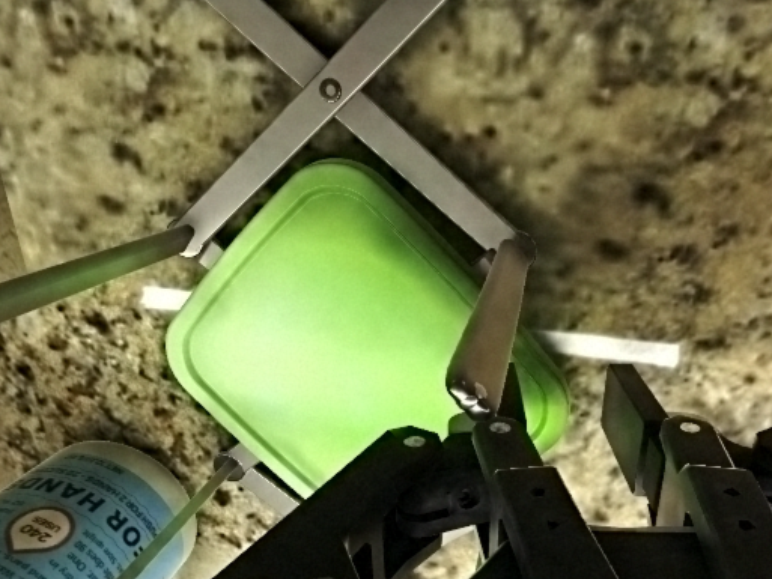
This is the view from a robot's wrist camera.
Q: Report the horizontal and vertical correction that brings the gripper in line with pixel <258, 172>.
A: left by 86 mm, then up by 61 mm
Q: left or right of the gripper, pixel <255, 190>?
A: left
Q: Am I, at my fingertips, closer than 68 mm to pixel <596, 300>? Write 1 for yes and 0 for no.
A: 1
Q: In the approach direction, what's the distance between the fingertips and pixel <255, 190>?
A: around 20 mm
